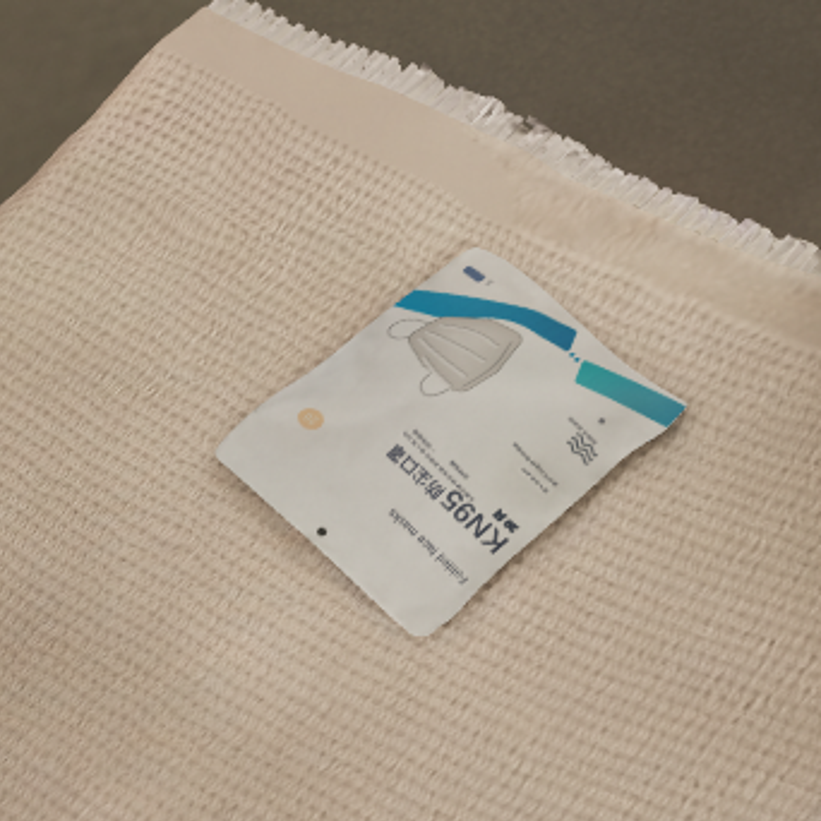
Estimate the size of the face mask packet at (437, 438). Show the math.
Actual span ≈ 22.7 cm
Edges: (316, 545), (574, 319)
Span in the image = √((574 − 316)² + (545 − 319)²) = 343 px
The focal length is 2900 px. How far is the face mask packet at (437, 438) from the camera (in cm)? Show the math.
Distance from the camera = focal length × actual span ÷ span in the image = 2900 × 22.7 ÷ 343 = 191.9 cm
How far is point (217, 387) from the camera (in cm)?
187.8
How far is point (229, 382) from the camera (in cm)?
187.8
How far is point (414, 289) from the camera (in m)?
1.88
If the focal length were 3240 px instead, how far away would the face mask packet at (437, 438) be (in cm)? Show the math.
Distance from the camera = focal length × actual span ÷ span in the image = 3240 × 22.7 ÷ 343 = 214.4 cm
